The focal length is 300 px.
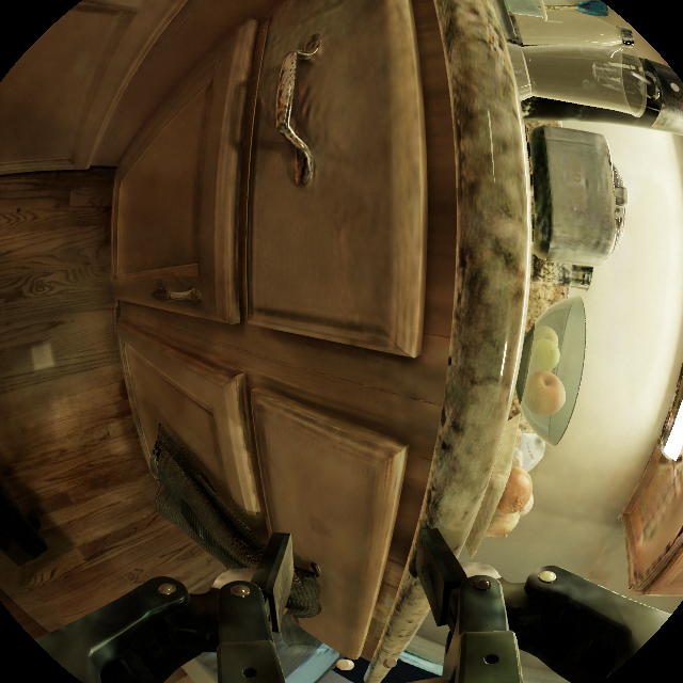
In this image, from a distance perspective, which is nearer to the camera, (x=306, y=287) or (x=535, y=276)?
(x=306, y=287)

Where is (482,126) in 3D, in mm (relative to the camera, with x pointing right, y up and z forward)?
(54, 82, 82)

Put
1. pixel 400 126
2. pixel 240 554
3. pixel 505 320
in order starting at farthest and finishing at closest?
pixel 240 554, pixel 400 126, pixel 505 320

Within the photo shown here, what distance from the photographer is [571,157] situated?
0.819ft

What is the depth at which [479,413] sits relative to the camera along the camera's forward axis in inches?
4.25

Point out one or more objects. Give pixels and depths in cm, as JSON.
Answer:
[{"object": "dark grey towel", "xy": [187, 491], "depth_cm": 31.8}, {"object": "cabinet door", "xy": [185, 272], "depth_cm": 27.5}, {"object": "glass bowl", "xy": [539, 397], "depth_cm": 39.9}, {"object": "onion", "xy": [521, 492], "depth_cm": 43.8}]

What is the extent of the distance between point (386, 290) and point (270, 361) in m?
0.134

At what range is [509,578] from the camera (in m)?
0.730

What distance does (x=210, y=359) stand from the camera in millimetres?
299

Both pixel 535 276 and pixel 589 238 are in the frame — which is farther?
pixel 535 276

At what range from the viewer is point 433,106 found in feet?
0.400

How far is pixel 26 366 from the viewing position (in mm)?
451

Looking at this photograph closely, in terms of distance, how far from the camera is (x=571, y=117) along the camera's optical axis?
0.320 meters

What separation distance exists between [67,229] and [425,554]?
932 mm

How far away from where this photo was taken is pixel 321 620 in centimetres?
27.7

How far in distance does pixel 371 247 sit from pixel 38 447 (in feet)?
3.245

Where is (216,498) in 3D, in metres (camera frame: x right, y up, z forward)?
(-0.157, -0.197, 0.310)

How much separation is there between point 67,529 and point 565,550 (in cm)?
162.6
